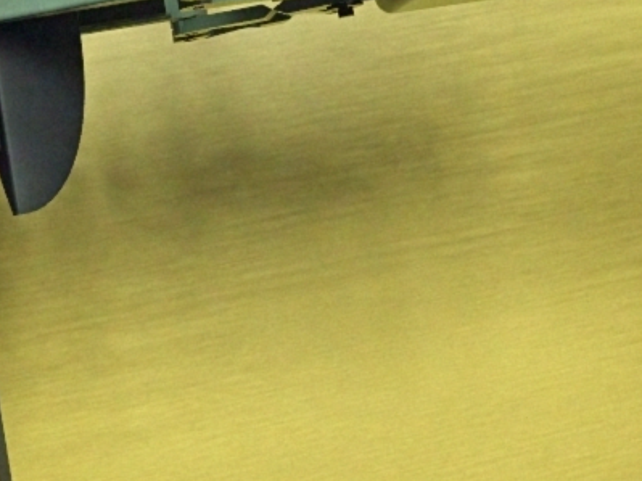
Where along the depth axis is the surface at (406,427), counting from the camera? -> 51.2 centimetres
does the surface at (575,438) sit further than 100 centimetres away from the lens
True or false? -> false
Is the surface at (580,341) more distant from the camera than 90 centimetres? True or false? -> false
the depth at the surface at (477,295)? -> 51.9 centimetres
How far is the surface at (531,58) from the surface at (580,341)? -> 12.6 centimetres
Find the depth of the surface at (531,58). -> 52.2 centimetres
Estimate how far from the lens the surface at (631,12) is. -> 53.5 centimetres
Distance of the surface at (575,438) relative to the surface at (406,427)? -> 7.9 centimetres
